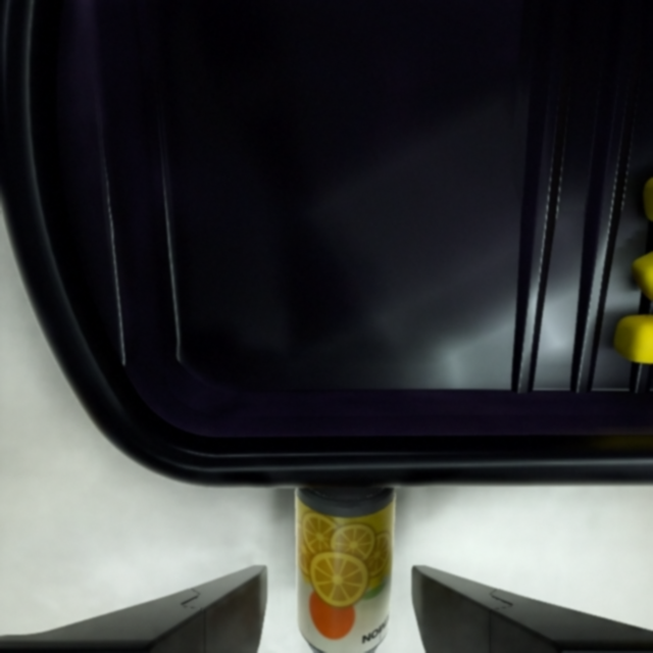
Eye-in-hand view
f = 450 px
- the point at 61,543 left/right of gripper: left
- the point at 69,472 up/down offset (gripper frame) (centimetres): up: 2.7
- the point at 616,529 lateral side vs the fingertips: right
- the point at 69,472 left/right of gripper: left
